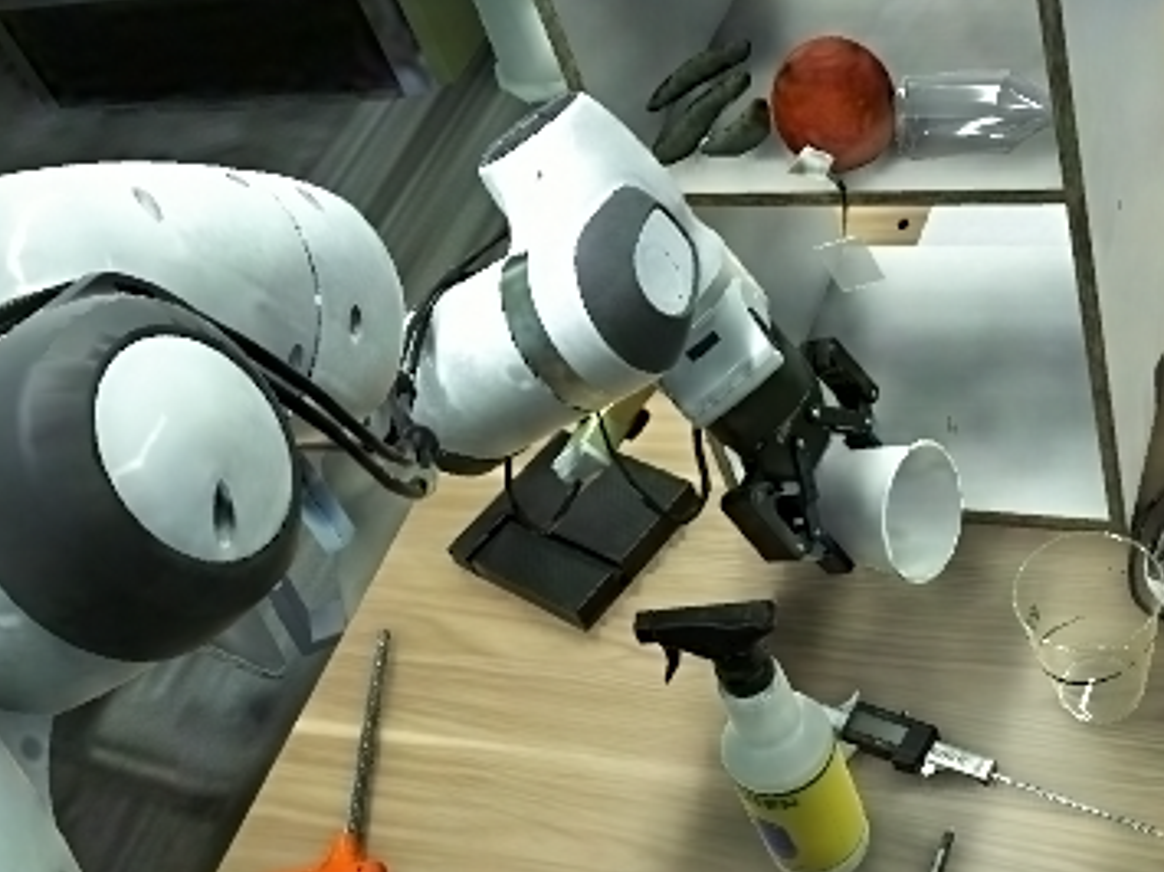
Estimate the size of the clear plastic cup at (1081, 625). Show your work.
Physical size ≈ 12.1 cm
Endpoints: (1062, 707), (1103, 531)
Size in pixels = √((1103 − 1062)² + (707 − 531)²) = 181 px
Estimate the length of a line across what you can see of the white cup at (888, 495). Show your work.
Physical size ≈ 8.2 cm
Endpoints: (883, 445), (897, 572)
Size in pixels = √((897 − 883)² + (572 − 445)²) = 128 px
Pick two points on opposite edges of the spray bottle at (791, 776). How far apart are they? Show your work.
Physical size ≈ 6.6 cm
Endpoints: (741, 797), (842, 755)
Size in pixels = √((842 − 741)² + (797 − 755)²) = 109 px
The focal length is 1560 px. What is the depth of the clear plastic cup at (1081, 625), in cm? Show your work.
Depth = focal length × physical size ÷ size in pixels = 1560 × 12.1 ÷ 181 = 104.3 cm
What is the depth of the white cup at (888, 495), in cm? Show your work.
Depth = focal length × physical size ÷ size in pixels = 1560 × 8.2 ÷ 128 = 99.9 cm
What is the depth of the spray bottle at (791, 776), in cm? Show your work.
Depth = focal length × physical size ÷ size in pixels = 1560 × 6.6 ÷ 109 = 94.5 cm
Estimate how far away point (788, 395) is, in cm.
93.9
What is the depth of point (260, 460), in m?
0.45
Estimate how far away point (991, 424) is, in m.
1.22
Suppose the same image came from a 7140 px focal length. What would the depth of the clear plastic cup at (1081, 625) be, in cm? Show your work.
Depth = focal length × physical size ÷ size in pixels = 7140 × 12.1 ÷ 181 = 477.3 cm
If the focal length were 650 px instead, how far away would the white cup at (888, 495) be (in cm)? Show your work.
Depth = focal length × physical size ÷ size in pixels = 650 × 8.2 ÷ 128 = 41.6 cm
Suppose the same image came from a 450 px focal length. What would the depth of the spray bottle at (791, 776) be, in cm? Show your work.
Depth = focal length × physical size ÷ size in pixels = 450 × 6.6 ÷ 109 = 27.2 cm
